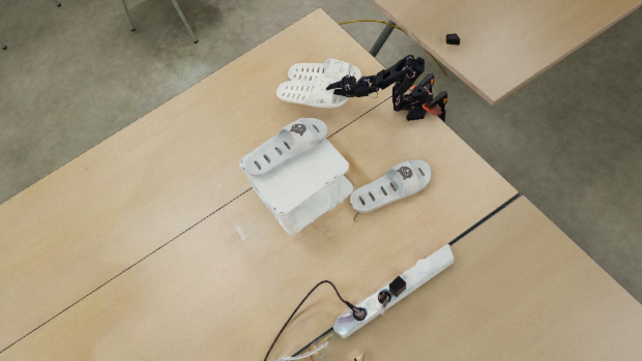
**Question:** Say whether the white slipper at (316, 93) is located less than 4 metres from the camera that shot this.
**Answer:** Yep.

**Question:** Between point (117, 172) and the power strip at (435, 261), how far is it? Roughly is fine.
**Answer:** Approximately 1.1 metres.

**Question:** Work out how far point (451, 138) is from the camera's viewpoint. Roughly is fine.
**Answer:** Looks like 1.7 metres.

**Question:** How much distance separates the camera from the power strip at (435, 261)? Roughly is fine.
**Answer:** Depth: 1.5 metres.

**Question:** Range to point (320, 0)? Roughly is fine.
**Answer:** Close to 3.2 metres.

